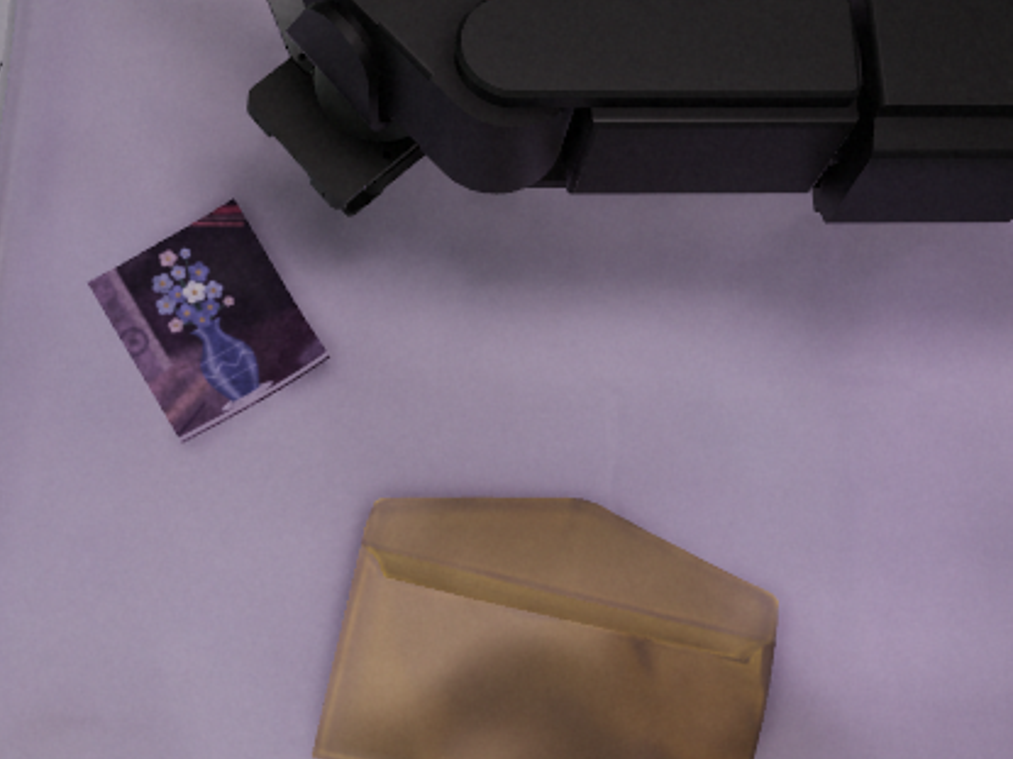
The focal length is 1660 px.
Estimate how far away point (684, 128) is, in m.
0.618
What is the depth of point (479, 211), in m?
0.893
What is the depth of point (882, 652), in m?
0.855
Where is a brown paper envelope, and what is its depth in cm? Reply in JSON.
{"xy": [477, 679], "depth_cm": 82.1}
